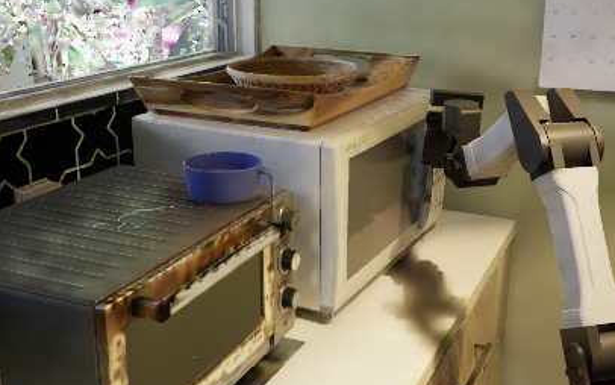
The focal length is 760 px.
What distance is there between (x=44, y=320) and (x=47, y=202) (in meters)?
0.29

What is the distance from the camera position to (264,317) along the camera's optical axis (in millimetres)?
1068

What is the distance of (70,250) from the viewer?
87.8cm

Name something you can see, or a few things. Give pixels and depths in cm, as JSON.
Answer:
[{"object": "blue cup", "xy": [205, 187], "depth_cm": 101.4}, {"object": "wooden tray", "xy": [203, 100], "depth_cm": 142.9}]

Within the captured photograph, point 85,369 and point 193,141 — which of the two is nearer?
point 85,369

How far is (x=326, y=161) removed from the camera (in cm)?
115.5

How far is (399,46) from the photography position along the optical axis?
171.6 centimetres

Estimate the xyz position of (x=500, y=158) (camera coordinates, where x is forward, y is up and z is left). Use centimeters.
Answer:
(109.8, 5.0, -28.2)

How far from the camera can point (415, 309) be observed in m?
1.29

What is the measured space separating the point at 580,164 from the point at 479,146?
20.8 cm

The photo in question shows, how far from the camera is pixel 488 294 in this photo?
151.9cm

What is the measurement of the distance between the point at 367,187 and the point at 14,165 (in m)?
0.56

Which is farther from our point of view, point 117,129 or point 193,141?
point 117,129

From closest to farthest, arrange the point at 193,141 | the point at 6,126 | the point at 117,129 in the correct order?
the point at 6,126, the point at 193,141, the point at 117,129

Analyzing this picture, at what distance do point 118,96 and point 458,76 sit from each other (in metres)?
0.74

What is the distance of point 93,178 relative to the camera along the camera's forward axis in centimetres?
115.2

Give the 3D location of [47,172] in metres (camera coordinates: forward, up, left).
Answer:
(1.273, 0.034, 0.428)

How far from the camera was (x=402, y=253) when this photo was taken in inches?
58.86
